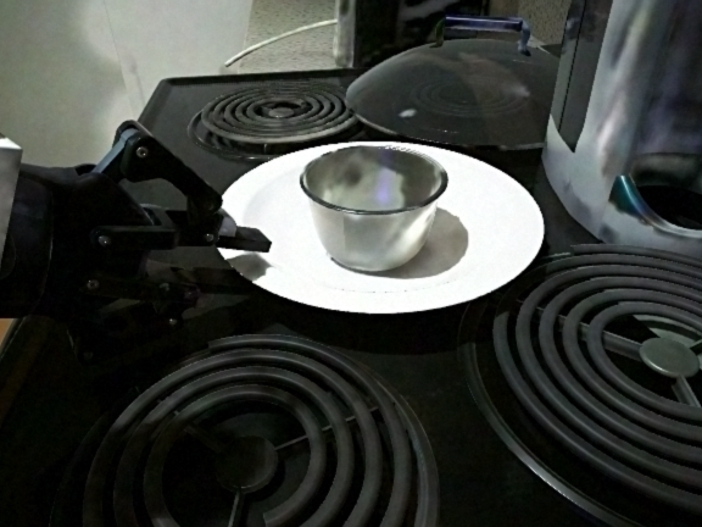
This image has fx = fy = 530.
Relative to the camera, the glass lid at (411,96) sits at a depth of 555 mm.
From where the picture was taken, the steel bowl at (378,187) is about 425 mm away.
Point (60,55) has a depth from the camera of 1759 mm.
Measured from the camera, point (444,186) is 358 mm away.
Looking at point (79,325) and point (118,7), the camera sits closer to point (79,325).
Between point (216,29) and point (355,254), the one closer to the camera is point (355,254).
